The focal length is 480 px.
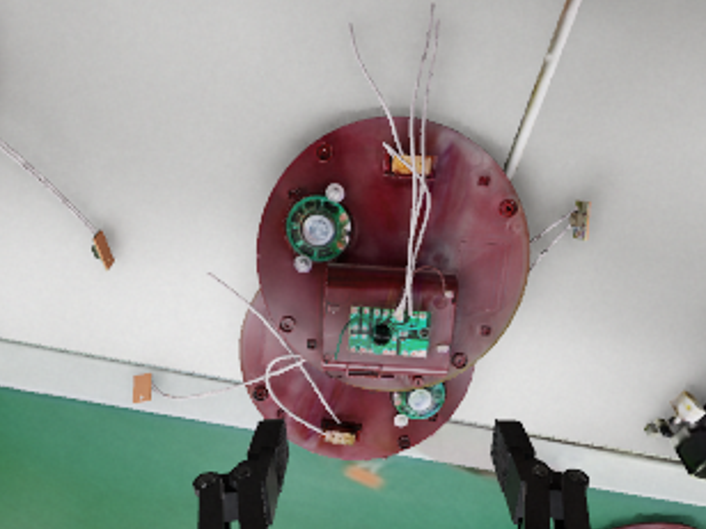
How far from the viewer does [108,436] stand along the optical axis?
1.088 feet

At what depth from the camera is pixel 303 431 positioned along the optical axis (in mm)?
261

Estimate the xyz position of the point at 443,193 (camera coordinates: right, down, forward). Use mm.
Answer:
(41, -30, 219)

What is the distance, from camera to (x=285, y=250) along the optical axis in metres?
0.23

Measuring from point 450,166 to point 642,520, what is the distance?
0.33 meters

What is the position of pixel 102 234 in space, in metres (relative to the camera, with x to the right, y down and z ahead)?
(-0.121, -0.012, 0.254)

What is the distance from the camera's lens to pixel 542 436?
30.0cm

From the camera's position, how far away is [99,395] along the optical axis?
30.9 cm

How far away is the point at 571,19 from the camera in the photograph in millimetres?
196

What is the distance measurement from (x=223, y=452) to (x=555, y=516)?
10.11 inches

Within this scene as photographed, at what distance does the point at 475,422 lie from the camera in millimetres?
299

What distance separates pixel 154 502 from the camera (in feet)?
1.20

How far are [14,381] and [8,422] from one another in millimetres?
47

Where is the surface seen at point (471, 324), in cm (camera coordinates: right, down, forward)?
(5.7, 3.0, 22.7)

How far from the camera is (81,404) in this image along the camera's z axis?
31.9 centimetres

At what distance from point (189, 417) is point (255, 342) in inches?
4.04
